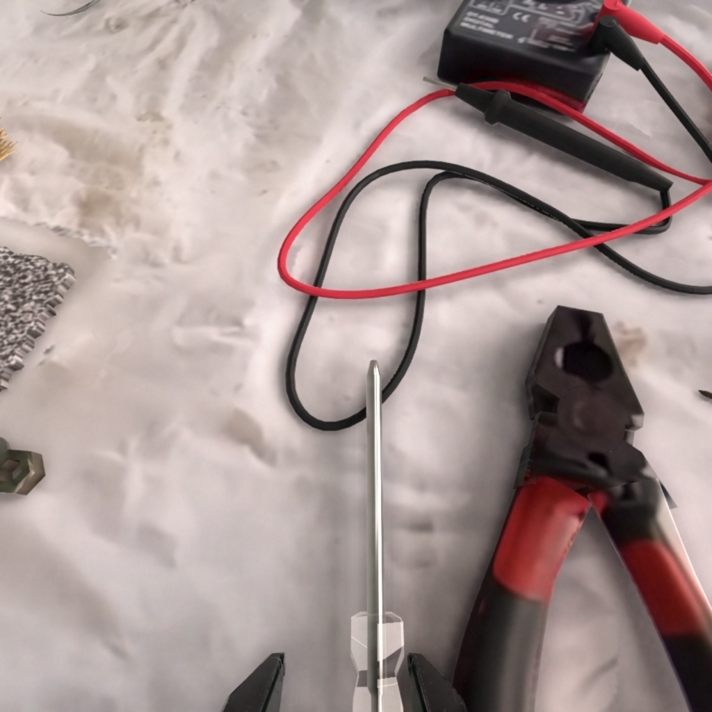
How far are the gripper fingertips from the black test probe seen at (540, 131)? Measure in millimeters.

212 millimetres.

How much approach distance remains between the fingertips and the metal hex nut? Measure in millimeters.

37 millimetres more.

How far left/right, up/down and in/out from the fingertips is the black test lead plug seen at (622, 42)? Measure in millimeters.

Head 114 millimetres right, 187 millimetres up and 117 millimetres forward.

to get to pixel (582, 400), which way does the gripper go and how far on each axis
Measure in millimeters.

75 millimetres right, 55 millimetres up and 43 millimetres forward, gripper frame.

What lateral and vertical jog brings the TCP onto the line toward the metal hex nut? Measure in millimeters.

102 millimetres left and 37 millimetres up.

